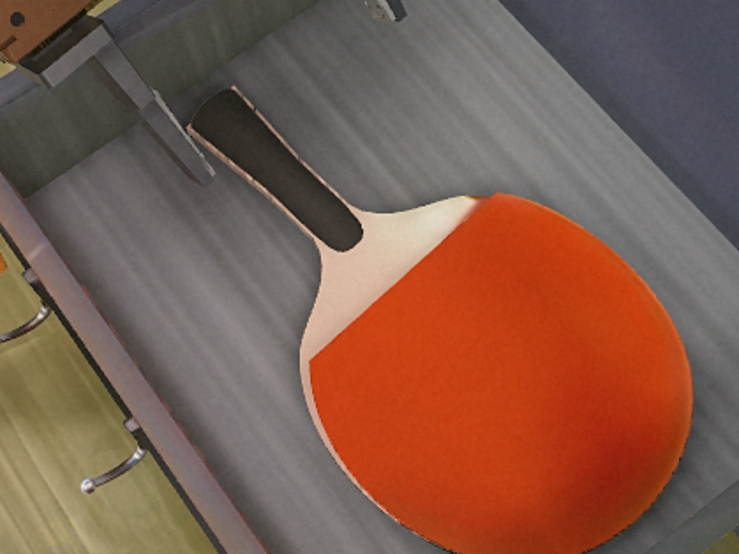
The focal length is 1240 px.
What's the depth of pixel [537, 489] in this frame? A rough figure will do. 0.51 meters.
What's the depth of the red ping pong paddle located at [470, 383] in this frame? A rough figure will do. 0.53 meters.
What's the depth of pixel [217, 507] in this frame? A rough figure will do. 0.45 meters.
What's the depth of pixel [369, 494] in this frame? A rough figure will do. 0.52 meters.
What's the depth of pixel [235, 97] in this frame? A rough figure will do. 0.58 meters.
